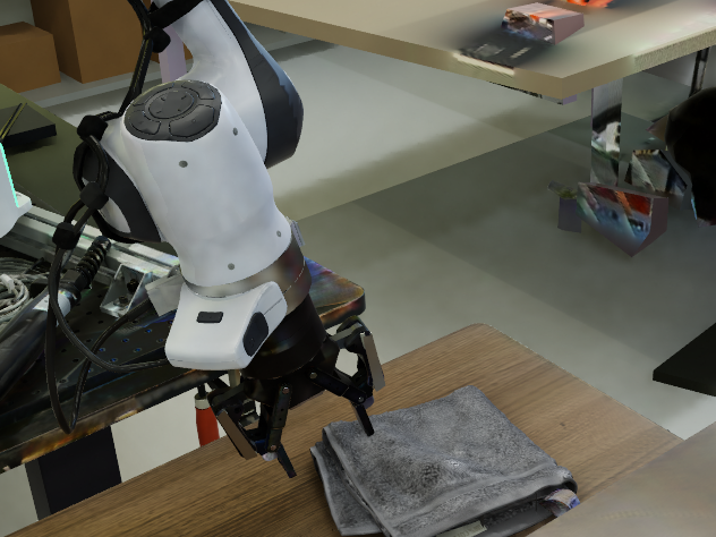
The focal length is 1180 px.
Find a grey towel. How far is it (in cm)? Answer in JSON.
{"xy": [401, 482], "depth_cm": 101.3}
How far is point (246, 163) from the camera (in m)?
0.833
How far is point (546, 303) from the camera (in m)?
2.739
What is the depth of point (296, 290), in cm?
89.1
